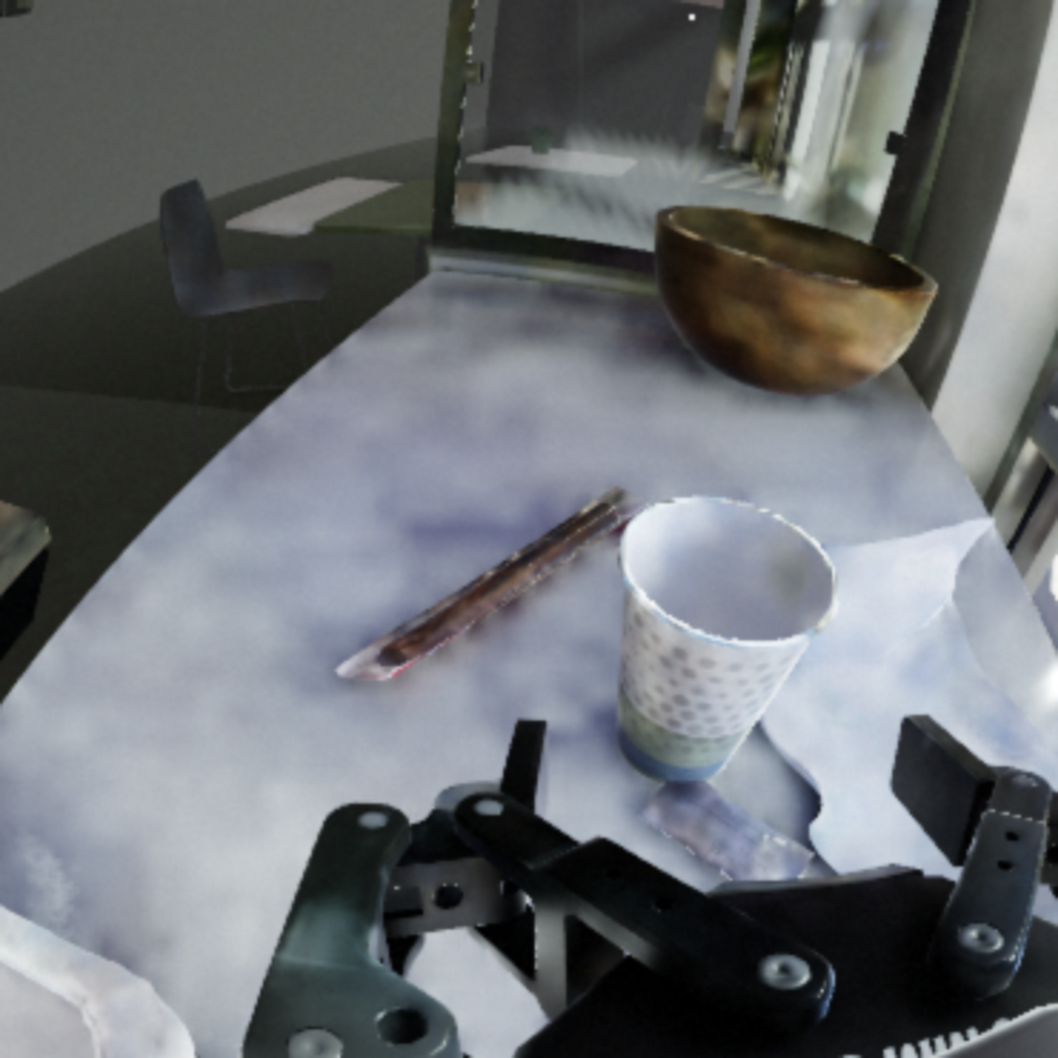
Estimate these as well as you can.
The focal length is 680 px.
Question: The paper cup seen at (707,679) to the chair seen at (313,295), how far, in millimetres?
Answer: 1898 millimetres

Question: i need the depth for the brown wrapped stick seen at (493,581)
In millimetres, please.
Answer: 379 millimetres

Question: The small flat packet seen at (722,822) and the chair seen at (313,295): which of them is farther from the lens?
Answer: the chair

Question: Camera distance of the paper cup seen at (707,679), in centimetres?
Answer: 24 centimetres

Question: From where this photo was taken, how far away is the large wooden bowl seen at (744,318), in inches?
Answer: 23 inches

